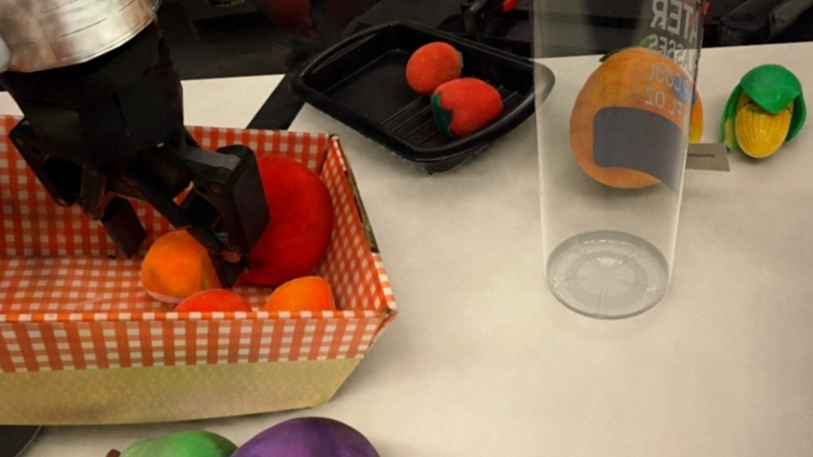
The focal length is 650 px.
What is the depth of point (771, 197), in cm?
42.1
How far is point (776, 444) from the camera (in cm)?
31.2
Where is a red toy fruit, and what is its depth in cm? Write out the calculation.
Pixel: (432, 58)
Endpoints: (408, 82), (458, 52)
Size in pixels = sqrt((458 - 408)^2 + (82 - 52)^2) = 58 px
Real size ≈ 5.2 cm
Depth = focal length * real size / size in pixels = 650 * 5.2 / 58 = 58.3 cm
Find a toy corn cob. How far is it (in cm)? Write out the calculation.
Pixel: (773, 121)
Endpoints: (745, 152), (787, 69)
Size in pixels = sqrt((787 - 745)^2 + (152 - 69)^2) = 93 px
Real size ≈ 6.7 cm
Depth = focal length * real size / size in pixels = 650 * 6.7 / 93 = 46.8 cm
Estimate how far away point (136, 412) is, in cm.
35.7
